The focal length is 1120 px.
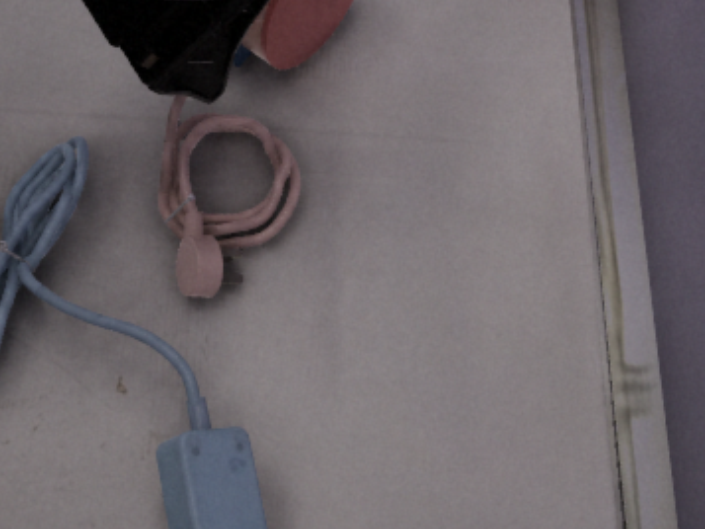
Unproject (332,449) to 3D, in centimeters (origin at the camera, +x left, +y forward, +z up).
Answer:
(1.1, 63.5, -10.5)

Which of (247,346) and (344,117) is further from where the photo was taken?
(344,117)

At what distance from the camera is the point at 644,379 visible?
693 mm

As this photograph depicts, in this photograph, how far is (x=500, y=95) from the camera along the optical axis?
768 mm

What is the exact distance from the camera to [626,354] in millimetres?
700

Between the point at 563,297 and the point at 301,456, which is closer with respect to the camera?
the point at 301,456

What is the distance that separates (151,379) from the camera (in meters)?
0.642

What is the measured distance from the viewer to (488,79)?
0.773 meters

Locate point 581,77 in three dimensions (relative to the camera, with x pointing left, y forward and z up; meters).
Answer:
(-0.160, 0.799, 0.131)

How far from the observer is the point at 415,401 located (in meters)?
0.655

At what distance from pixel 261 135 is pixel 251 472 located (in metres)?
0.230

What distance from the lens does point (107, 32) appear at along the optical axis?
56.3cm

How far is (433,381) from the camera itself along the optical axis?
66.2cm

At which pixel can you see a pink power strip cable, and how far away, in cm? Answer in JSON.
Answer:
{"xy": [174, 111], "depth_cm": 66.4}

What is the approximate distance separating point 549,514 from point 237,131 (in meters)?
0.303

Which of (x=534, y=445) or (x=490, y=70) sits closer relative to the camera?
(x=534, y=445)

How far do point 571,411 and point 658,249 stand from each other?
0.124m

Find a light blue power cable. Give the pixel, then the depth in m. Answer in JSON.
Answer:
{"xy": [168, 356], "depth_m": 0.584}

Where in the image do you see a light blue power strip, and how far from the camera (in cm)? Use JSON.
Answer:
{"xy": [220, 472], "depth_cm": 56.2}

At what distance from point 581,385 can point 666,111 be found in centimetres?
18.3
